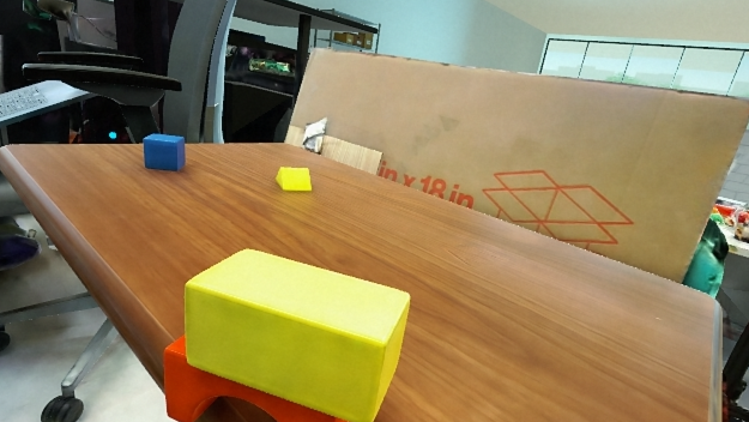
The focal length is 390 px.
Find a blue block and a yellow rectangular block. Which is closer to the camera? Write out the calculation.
Blue block: at (162, 156), depth ≈ 39.1 cm
Yellow rectangular block: at (327, 351), depth ≈ 10.2 cm
Comparison: 10.2 < 39.1
Closer to the camera: yellow rectangular block
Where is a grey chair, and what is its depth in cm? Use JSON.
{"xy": [209, 30], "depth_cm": 88.5}
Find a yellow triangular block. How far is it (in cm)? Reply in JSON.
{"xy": [290, 175], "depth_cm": 40.6}
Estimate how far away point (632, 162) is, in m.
0.377
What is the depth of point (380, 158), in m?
0.558
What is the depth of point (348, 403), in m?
0.105
